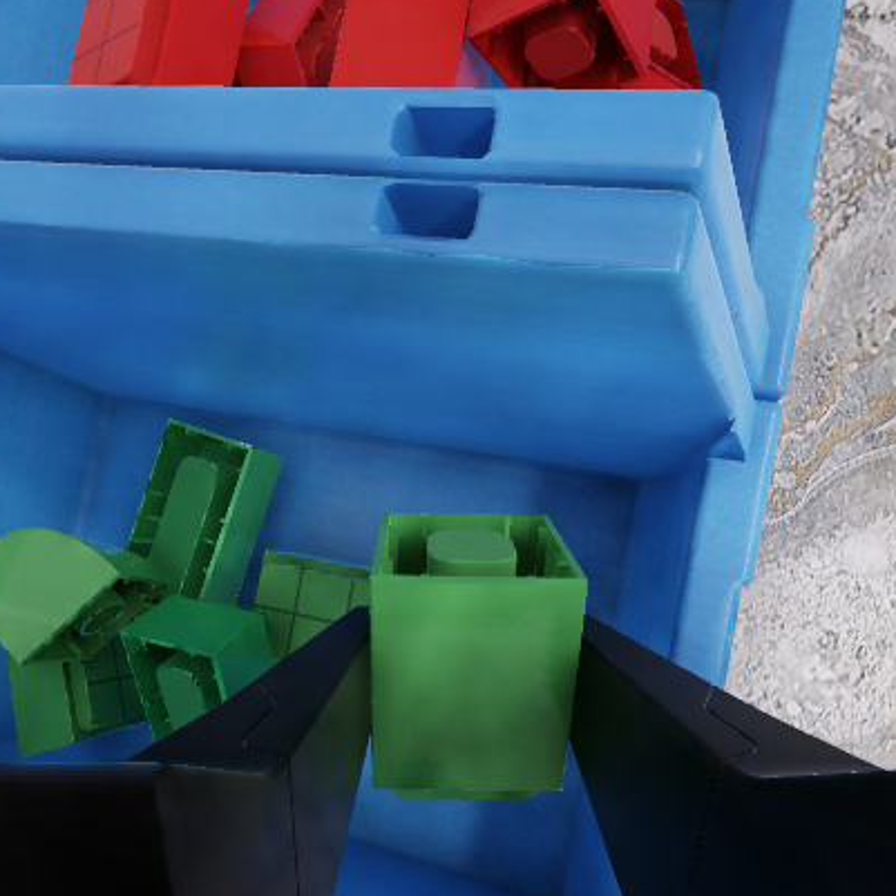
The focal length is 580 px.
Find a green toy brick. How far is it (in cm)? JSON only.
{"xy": [503, 713], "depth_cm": 9.2}
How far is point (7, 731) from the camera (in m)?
0.205
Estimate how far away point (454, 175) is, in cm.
7.3
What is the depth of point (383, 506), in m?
0.192
